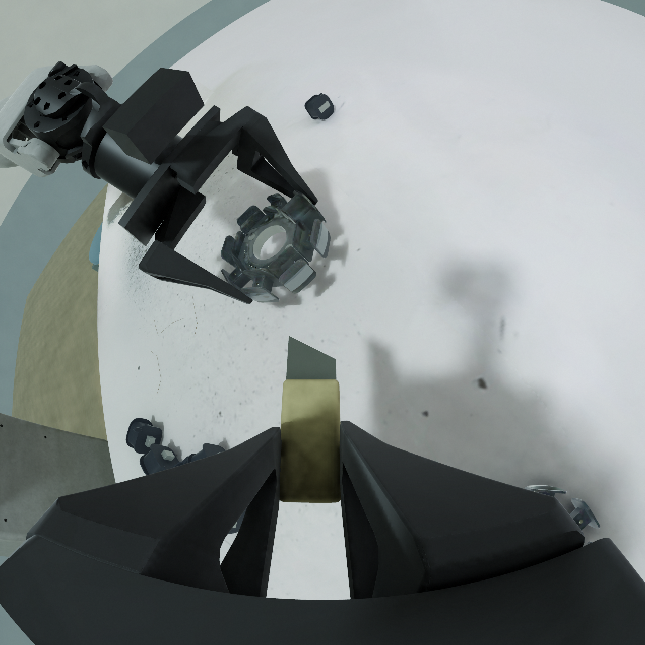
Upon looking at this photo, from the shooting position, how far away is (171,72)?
0.368 feet

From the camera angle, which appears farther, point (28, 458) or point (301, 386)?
point (28, 458)

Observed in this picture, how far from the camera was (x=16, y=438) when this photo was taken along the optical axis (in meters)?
0.298

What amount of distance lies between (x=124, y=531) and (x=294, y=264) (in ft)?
0.621

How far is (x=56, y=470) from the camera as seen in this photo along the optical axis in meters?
0.332

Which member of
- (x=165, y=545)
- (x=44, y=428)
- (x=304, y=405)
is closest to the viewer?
(x=165, y=545)

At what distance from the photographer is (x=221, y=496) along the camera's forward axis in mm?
44

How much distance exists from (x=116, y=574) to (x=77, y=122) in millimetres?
272

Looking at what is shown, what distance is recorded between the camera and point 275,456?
0.286 feet

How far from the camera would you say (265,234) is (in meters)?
0.245

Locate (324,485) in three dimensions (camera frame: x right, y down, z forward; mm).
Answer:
(1, 50, 92)

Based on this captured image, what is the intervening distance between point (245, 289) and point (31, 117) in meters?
0.223

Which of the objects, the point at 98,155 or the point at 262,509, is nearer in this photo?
the point at 262,509

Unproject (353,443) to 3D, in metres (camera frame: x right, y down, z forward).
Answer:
(0.007, 0.025, 0.066)

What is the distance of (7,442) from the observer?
0.280 metres

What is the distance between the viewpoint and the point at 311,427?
0.103 metres

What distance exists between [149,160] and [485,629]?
0.177 m
